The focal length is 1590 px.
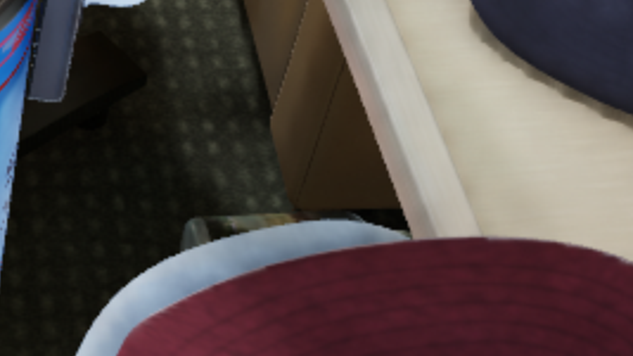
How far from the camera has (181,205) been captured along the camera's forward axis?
4.842 feet

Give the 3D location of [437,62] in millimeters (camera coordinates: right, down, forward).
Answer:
(50, -48, 665)

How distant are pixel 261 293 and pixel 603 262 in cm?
10.3

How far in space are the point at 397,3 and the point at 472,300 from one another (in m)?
0.261

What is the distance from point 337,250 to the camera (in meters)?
0.452

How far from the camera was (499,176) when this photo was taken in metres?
0.632

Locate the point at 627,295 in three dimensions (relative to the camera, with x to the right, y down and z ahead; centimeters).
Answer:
(8.8, 3.3, 45.5)

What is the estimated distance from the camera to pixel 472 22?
0.685 m

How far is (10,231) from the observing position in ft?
4.645

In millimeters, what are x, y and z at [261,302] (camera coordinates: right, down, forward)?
(-15, 33, 430)

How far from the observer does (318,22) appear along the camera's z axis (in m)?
1.285

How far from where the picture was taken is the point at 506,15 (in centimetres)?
67.1

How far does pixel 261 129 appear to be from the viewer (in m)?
1.555

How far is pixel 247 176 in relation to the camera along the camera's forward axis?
59.63 inches

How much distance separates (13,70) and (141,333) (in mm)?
133
